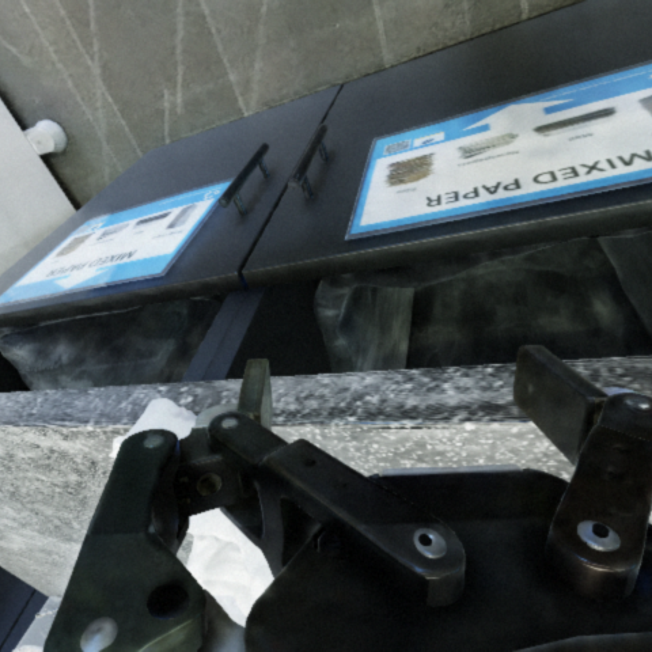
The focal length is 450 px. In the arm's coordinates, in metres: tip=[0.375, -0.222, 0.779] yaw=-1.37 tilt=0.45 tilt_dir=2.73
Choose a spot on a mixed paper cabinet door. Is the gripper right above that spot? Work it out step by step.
Mixed paper cabinet door: at (188, 215)
Going straight down, the gripper lands at: (429, 7)
Gap right in the image ≈ -0.259 m
Gap up in the image ≈ -0.133 m
Image right, in the arm's axes = (cos(yaw), sin(yaw)) = (cos(-1.37), sin(-1.37)) = (0.199, -0.980)
Image up, in the arm's axes = (-sin(yaw), cos(yaw)) = (0.980, 0.199)
Move = gap right · image right + gap up · image up = -0.259 · (0.199, -0.980) + (-0.133) · (0.980, 0.199) = (-0.182, 0.227) m
Goal = tip + move = (0.375, -0.222) + (-0.182, 0.227) = (0.193, 0.005) m
Length of the move = √((-0.182)² + 0.227²) = 0.291 m
Lined up (within 0.02 m)? 0.291 ≥ 0.02, so no
